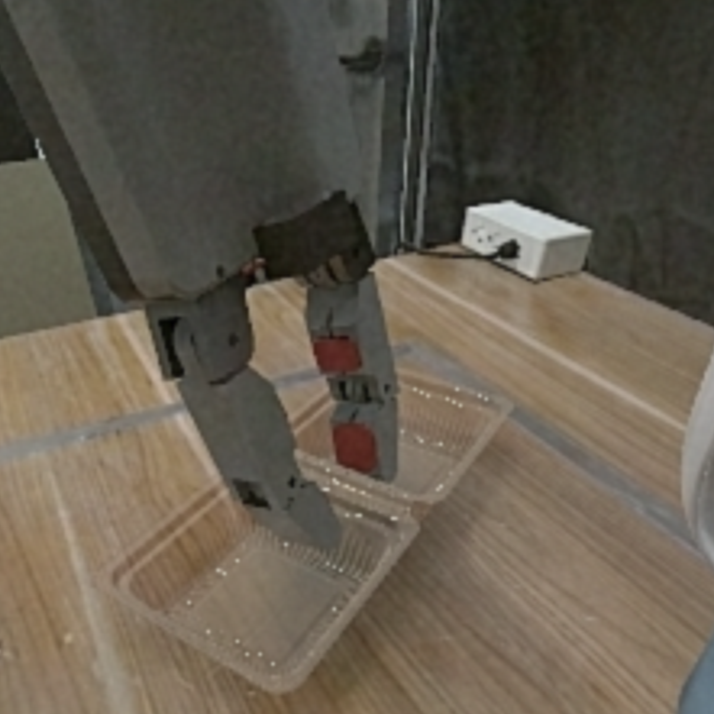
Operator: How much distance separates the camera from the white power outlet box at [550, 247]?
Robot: Roughly 73.5 cm
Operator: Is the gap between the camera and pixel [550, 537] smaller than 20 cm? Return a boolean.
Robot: False
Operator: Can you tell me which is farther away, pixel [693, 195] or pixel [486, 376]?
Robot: Pixel [693, 195]
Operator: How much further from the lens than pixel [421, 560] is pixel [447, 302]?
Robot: Roughly 35.1 cm
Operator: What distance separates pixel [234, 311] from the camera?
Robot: Roughly 26.9 cm
